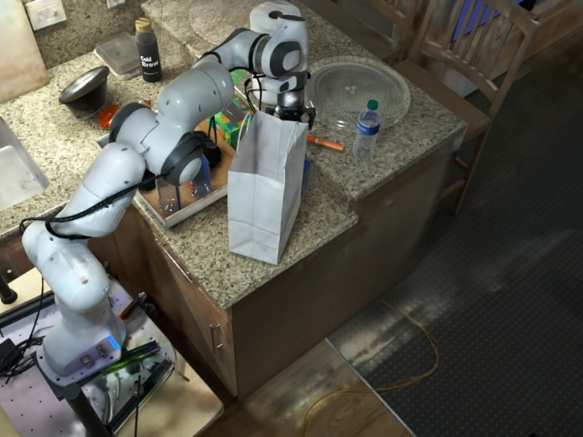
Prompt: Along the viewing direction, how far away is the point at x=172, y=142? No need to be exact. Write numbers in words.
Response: One hundred twenty-four centimetres.

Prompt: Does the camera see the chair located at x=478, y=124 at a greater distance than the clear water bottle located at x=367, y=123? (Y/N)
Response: Y.

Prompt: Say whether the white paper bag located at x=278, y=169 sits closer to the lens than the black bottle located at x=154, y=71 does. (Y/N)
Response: Y.

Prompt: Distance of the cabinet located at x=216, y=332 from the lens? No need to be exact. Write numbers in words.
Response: One hundred ninety-one centimetres.

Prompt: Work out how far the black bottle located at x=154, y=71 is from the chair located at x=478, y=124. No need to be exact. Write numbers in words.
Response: One hundred twenty-five centimetres.

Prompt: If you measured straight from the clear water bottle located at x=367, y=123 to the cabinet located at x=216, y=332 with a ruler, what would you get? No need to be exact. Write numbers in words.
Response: Eighty-one centimetres.

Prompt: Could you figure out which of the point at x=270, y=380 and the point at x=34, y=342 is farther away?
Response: The point at x=270, y=380.

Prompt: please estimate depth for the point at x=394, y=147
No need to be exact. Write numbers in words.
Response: One hundred eighty-two centimetres.

